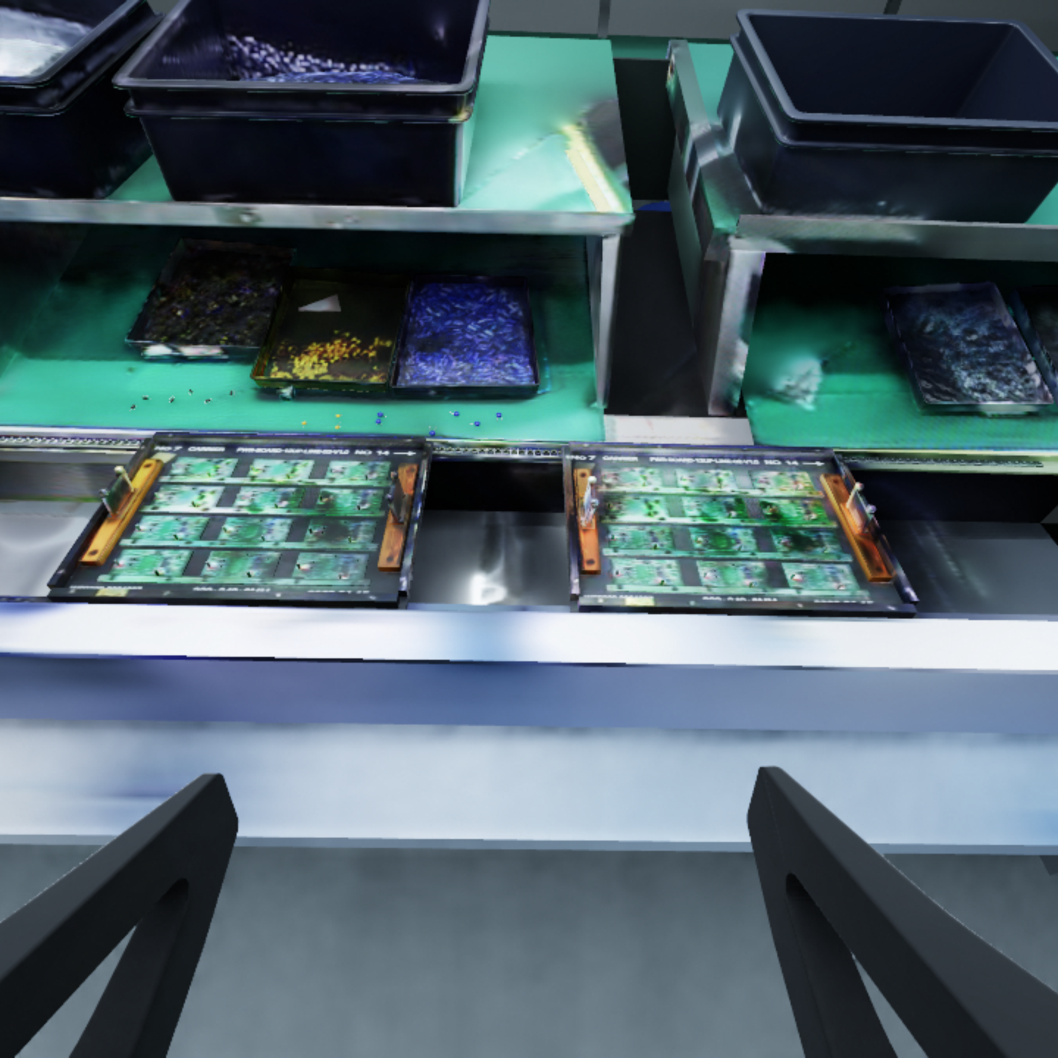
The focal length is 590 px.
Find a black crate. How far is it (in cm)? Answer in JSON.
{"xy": [986, 131], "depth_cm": 55.1}
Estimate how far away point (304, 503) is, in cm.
62.0
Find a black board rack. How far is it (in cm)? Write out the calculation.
Location: (156, 460)
Edges: (92, 517), (421, 523)
Size in the image = √((421 - 92)² + (523 - 517)²) = 329 px
True size ≈ 32.8 cm
Distance = focal length · true size / size in the image = 590 · 32.8 / 329 = 58.8 cm
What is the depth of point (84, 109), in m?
0.569
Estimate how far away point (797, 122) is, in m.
0.547
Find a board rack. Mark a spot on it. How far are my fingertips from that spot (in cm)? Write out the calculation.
Where the fingertips would meet: at (488, 795), depth ≈ 10.1 cm
Board rack: at (676, 544), depth ≈ 59.6 cm
Ahead = object depth - fingertip depth = 59.6 - 10.1 = 49.5 cm
Right of the fingertips ≈ 15.8 cm
Down from the fingertips ≈ -3.0 cm
Straight-line distance = √(ahead² + right² + down²) = √(49.5² + 15.8² + (-3.0)²) = 52.0 cm
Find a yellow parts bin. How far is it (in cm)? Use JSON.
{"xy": [350, 351], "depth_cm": 75.6}
